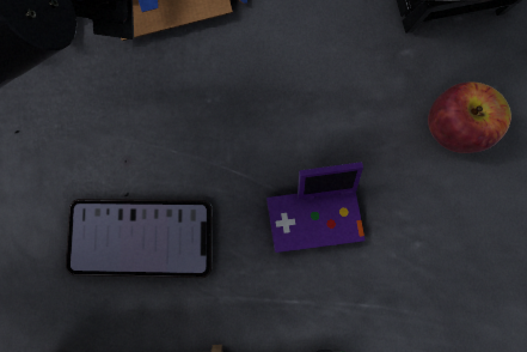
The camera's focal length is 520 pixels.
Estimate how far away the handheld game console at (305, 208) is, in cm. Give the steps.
Actual span ~ 9.1 cm
Endpoints: (269, 213), (357, 202)
Span in the image = sqrt((357 - 269)**2 + (213 - 202)**2) = 89 px
Distance = focal length * actual span / span in the image = 520 * 9.1 / 89 = 53.2 cm
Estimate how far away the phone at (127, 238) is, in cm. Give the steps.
Actual span ~ 15.6 cm
Endpoints: (66, 238), (212, 238)
Span in the image = 212 - 66 = 146 px
Distance = focal length * actual span / span in the image = 520 * 15.6 / 146 = 55.6 cm
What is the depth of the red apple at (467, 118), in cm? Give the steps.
Actual span ~ 7.5 cm
Endpoints: (441, 145), (496, 90)
Span in the image = sqrt((496 - 441)**2 + (145 - 90)**2) = 78 px
Distance = focal length * actual span / span in the image = 520 * 7.5 / 78 = 50.0 cm
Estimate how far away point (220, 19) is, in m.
0.611
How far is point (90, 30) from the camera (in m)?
0.620
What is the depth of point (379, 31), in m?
0.594
